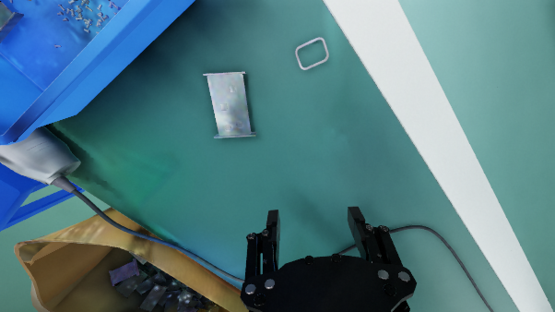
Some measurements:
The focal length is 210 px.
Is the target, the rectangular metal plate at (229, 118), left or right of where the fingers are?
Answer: Relative to my fingers, the rectangular metal plate at (229, 118) is on my left.
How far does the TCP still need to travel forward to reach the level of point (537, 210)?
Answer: The forward distance from the fingertips along the tool axis to point (537, 210) is 3.7 inches.
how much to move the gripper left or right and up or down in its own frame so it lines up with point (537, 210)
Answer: The in-plane displacement from the gripper axis to point (537, 210) amounts to 13.2 inches right and 2.9 inches down.
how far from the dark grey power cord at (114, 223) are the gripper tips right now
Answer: The separation between the fingertips and the dark grey power cord at (114, 223) measures 9.5 inches.
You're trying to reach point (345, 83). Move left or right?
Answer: Horizontally, point (345, 83) is offset from the gripper to the right.
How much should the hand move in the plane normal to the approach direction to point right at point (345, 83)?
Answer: In the gripper frame, pointing the fingers straight at point (345, 83) calls for a shift of 1.5 inches right and 3.8 inches up.
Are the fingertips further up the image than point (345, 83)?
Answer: No.
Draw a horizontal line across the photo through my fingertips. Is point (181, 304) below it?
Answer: Yes.
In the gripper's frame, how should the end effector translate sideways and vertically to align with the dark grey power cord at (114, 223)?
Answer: To center the dark grey power cord at (114, 223) on the tool axis, the gripper moves 8.9 inches left and 2.2 inches down.
